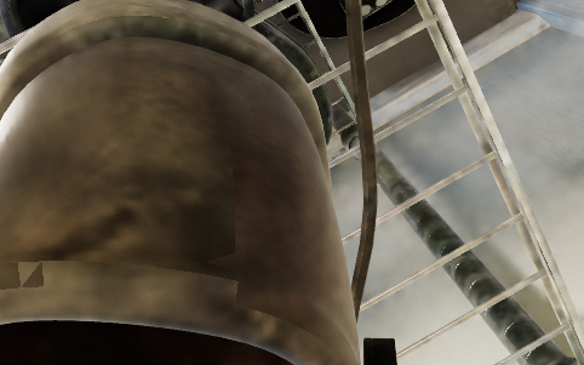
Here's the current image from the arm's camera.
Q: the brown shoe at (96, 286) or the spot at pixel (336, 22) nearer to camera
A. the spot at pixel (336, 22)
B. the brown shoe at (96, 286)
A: B
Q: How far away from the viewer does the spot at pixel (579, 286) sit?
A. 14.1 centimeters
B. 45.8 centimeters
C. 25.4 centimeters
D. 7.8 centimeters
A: B
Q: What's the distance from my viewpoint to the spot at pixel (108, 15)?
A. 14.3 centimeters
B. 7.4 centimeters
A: A
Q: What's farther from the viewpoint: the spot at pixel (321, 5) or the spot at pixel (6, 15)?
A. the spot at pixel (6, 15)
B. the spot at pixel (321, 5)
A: B
